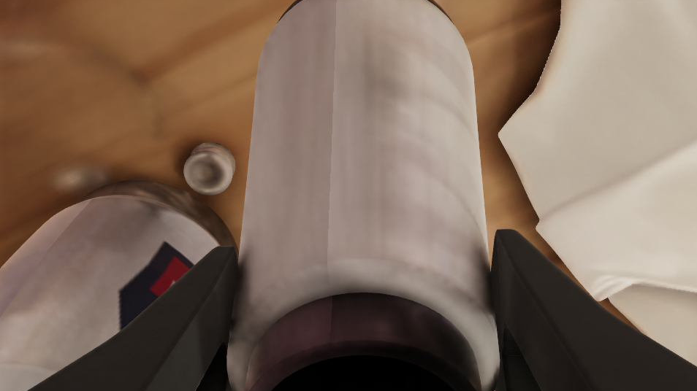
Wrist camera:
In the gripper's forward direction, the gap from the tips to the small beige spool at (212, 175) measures 16.8 cm.
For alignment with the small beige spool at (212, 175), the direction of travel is left.
